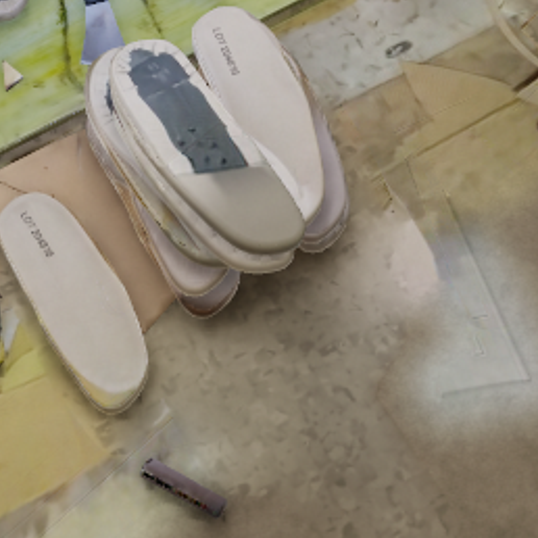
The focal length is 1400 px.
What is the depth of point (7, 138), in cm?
150.3
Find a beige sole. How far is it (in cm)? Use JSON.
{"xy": [101, 347], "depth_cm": 141.0}
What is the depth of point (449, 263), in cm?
149.6
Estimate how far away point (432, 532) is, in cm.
138.5
